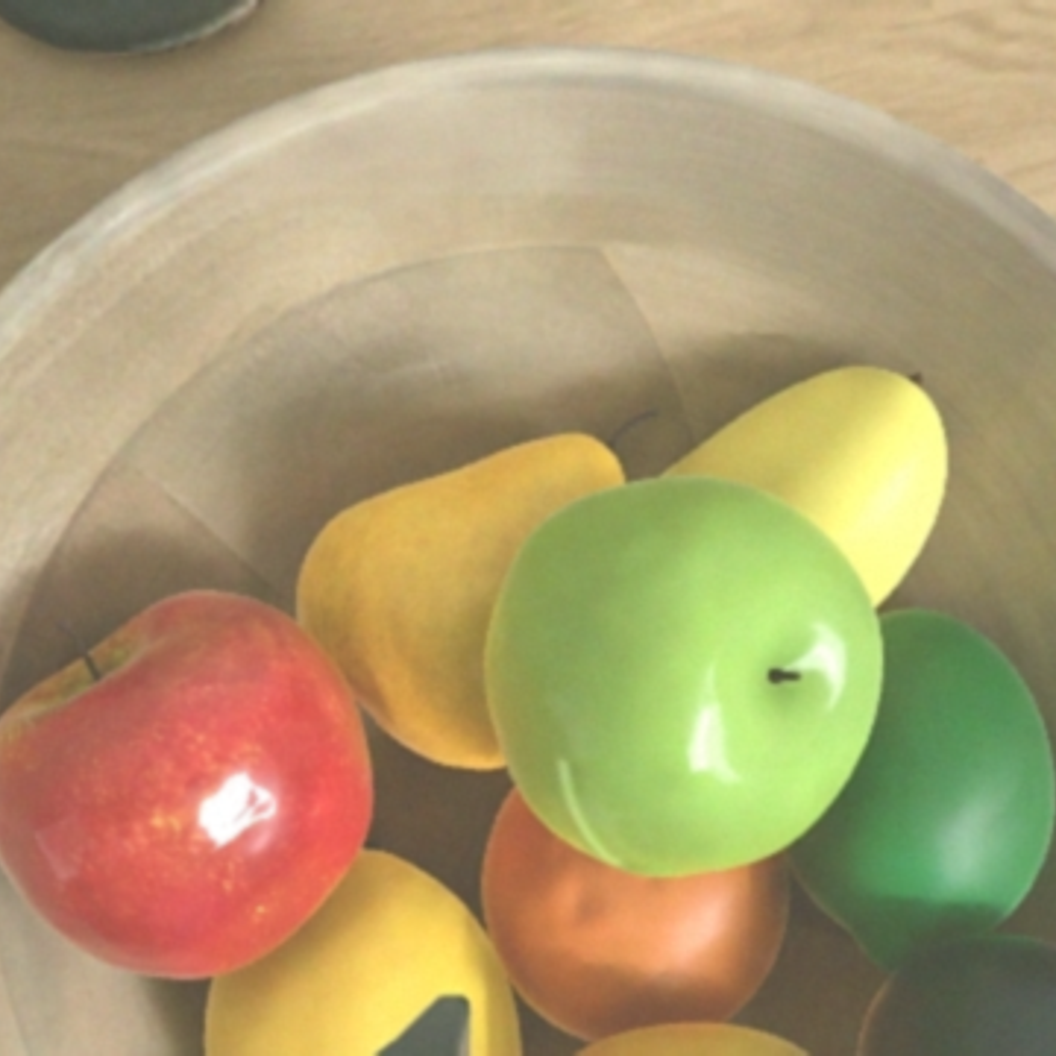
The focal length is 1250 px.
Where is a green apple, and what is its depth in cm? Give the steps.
Pixel: (635, 743)
Opposite edges: (683, 475), (683, 877)
Span in pixels = 877 - 475 = 402 px
Physical span ≈ 7.6 cm
Depth = focal length × physical span / span in pixels = 1250 × 7.6 / 402 = 23.6 cm
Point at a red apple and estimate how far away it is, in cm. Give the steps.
Pixel: (159, 752)
Opposite edges: (80, 950), (281, 612)
Span in pixels = √((281 - 80)² + (950 - 612)²) = 393 px
Physical span ≈ 7.6 cm
Depth = focal length × physical span / span in pixels = 1250 × 7.6 / 393 = 24.2 cm
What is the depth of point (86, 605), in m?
0.293
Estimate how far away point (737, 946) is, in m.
0.280
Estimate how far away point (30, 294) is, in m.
0.258
